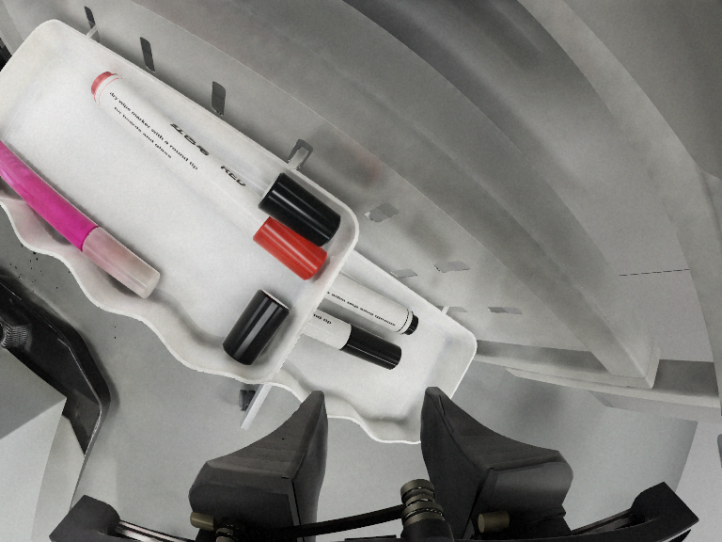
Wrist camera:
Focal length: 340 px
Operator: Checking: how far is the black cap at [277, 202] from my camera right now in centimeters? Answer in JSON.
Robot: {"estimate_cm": 12.4}
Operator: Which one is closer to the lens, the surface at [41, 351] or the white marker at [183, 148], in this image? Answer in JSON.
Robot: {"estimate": "white marker at [183, 148]"}
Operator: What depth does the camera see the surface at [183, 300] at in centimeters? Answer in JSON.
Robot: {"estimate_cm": 14.0}
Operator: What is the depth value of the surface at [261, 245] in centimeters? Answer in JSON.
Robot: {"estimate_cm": 14.0}
